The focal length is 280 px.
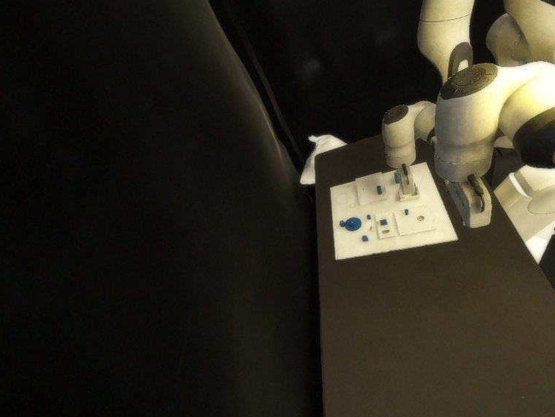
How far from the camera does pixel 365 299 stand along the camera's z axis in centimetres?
87.7

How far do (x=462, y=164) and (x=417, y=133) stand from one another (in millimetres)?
418

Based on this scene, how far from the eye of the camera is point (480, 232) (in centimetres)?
87.5

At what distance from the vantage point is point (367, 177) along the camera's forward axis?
1.21 m

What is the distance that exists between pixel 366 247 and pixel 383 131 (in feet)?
1.27

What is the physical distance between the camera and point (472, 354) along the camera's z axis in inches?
26.56

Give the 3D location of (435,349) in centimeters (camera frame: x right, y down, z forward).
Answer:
(42.3, 37.3, 71.1)

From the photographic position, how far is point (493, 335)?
2.246 ft

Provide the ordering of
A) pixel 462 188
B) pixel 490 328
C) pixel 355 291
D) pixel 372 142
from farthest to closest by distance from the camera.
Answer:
pixel 372 142, pixel 355 291, pixel 490 328, pixel 462 188

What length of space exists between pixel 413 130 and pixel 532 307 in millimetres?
563

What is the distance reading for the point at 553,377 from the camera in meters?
0.59

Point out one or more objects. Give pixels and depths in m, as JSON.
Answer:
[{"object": "white task board", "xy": [425, 201], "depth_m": 1.024}]

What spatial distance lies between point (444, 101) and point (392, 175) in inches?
29.56

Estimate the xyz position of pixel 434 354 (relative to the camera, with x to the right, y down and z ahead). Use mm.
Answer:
(418, 382, 705)

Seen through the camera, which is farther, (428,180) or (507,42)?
(428,180)

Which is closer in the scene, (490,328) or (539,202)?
(490,328)

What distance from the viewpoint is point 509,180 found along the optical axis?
0.97 m

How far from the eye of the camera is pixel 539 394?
0.58 meters
